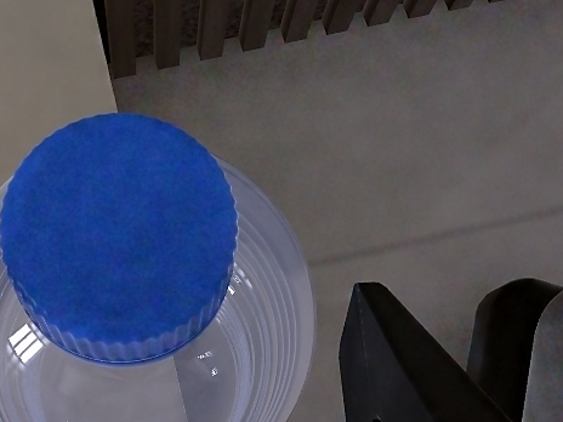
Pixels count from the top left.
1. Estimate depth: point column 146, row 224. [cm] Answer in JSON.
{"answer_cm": 9}
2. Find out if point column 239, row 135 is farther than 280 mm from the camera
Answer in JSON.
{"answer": true}
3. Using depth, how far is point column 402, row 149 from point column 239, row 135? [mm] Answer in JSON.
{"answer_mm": 125}
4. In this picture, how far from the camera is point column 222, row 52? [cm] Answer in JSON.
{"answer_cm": 63}
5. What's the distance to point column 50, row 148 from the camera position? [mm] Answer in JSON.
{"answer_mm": 93}
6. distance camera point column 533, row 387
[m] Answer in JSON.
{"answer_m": 0.45}
